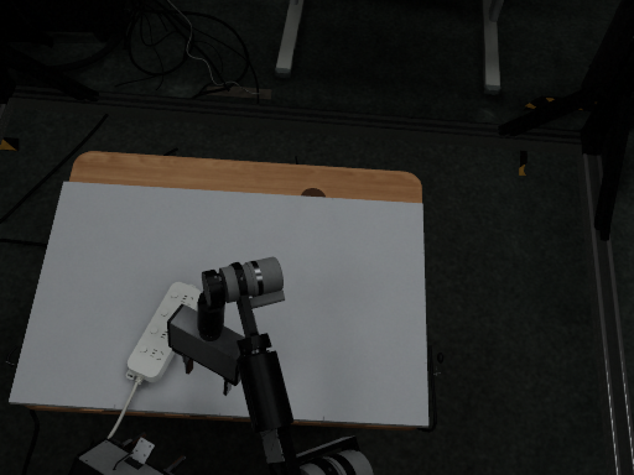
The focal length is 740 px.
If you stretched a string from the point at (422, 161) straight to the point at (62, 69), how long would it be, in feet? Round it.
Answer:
4 feet
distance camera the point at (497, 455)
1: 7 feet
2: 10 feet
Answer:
1
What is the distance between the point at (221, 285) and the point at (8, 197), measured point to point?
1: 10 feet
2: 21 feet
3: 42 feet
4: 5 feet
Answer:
4
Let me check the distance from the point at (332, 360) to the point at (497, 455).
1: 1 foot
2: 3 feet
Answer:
2
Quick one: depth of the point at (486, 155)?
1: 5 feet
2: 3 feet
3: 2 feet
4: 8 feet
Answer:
4
